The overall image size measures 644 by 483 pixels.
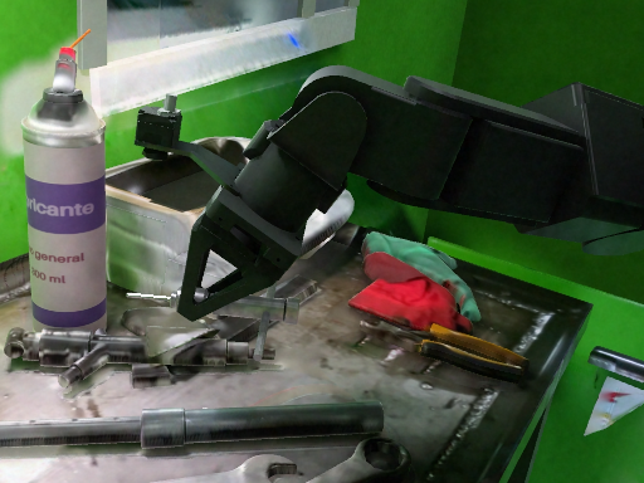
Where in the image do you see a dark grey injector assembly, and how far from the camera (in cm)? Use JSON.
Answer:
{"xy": [52, 346], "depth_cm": 62.1}

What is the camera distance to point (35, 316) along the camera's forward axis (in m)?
0.662

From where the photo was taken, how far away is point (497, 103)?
0.518 m

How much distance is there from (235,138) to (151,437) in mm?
492

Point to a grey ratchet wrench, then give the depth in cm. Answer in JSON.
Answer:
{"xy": [154, 428], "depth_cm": 54.5}

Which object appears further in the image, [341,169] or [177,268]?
[177,268]

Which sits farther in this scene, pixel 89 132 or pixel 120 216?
pixel 120 216

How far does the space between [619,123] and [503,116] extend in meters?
0.133

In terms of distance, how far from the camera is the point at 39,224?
0.619m

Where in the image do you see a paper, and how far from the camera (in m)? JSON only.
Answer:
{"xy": [610, 403], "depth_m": 0.971}

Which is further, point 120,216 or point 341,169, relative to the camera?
point 120,216

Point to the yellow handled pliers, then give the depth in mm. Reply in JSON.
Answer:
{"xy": [491, 361], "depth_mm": 696}

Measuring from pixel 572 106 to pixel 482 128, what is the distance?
111mm

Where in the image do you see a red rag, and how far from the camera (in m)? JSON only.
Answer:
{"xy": [411, 298], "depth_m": 0.796}

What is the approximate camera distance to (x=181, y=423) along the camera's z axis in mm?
551

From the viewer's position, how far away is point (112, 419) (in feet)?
1.800

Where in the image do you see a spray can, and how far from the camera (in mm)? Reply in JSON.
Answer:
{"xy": [67, 206], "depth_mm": 612}

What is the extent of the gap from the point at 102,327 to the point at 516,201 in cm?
39.1

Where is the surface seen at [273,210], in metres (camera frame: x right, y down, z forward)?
(-0.032, -0.020, 0.489)

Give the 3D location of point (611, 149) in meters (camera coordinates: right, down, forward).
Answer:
(0.218, -0.070, 0.557)

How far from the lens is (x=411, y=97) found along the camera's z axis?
1.563ft

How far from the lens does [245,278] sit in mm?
504

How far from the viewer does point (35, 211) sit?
2.023 ft
